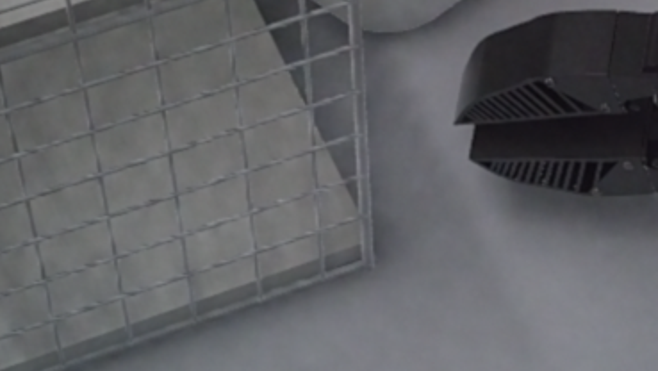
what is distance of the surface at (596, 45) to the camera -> 1067 mm
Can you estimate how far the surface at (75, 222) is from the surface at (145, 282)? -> 36 mm
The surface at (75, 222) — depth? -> 1136 mm
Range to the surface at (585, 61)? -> 1064 mm
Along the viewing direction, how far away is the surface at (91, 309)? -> 1090 mm
